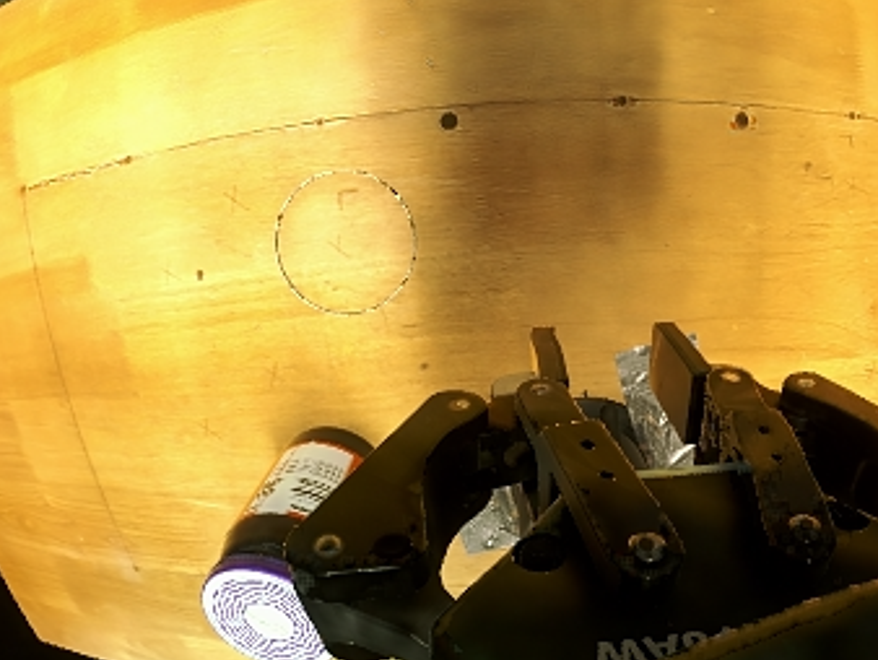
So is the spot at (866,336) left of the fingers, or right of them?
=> right
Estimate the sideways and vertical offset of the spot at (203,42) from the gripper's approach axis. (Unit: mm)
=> left: 195 mm, up: 123 mm
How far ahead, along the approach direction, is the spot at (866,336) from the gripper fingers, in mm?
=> 119 mm
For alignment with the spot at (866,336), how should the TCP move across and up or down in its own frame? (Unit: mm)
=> right: 210 mm, down: 49 mm
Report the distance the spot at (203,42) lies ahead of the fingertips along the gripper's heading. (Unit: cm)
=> 14.5 cm
